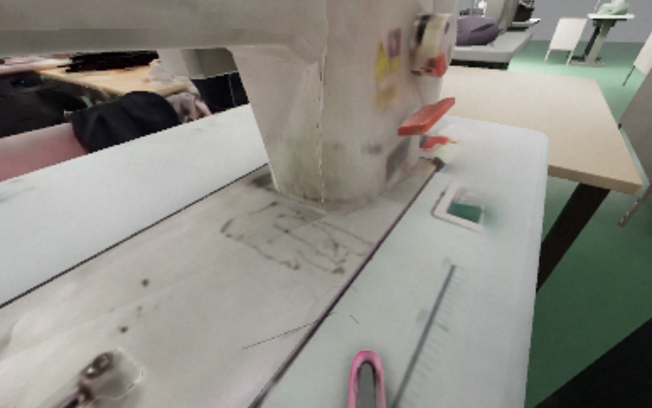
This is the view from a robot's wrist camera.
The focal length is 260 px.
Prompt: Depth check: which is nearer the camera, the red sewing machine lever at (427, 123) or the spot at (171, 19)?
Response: Going with the spot at (171, 19).

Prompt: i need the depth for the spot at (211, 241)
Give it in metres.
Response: 0.223 m.

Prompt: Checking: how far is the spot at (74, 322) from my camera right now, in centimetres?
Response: Somewhere near 17.5 cm.

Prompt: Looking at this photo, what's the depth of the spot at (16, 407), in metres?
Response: The spot at (16, 407) sits about 0.140 m away.

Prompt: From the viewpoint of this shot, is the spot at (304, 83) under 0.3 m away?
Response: Yes

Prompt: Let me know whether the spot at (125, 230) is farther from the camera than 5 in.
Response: Yes

